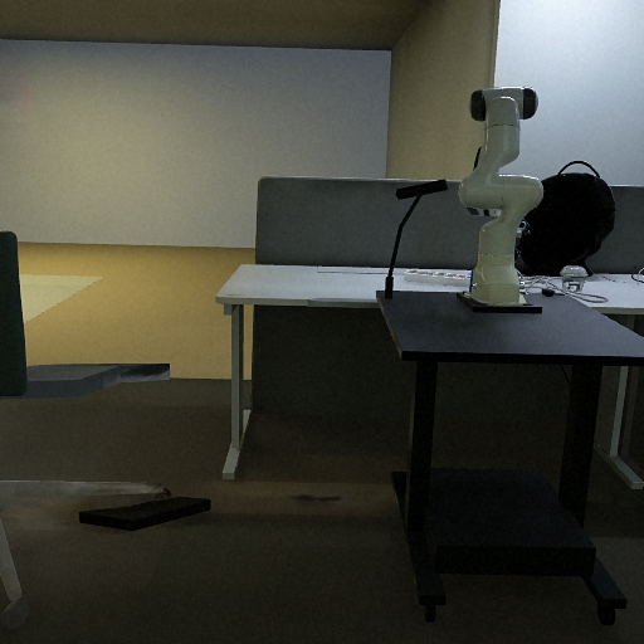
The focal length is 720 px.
**Guess how far the white power strip located at (423,277) is from the lens. (Unit: m) Leave out the unit.**
2.91

**Which one's further back, the spot at (556,195) or the spot at (487,268)?**
spot at (556,195)

**Let me know whether the spot at (639,103) is farther from the camera than 6 m.**
no

**Which is farther from the spot the photo was taken from, the spot at (507,352) or the spot at (311,263)?**
spot at (311,263)

**Quick one: depth of the spot at (333,345), in m? Leave out the unit.**
3.36

**From this vantage point, how far off is the spot at (394,384), in m? Leave out the unit.**
3.41

**Using depth, how far is the white power strip located at (423,277) from the spot at (333,345), in m? Leave out the unit.**
0.64

